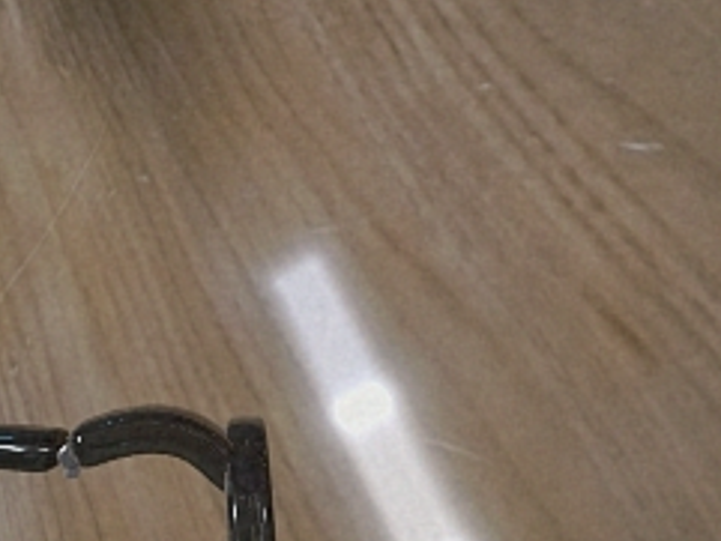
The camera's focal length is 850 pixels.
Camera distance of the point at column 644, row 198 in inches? Around 8.3 inches.
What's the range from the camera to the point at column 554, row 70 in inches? Depth: 9.0 inches.
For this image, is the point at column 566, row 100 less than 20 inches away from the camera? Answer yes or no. yes
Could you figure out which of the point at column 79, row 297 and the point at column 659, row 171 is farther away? The point at column 79, row 297 lies farther out.
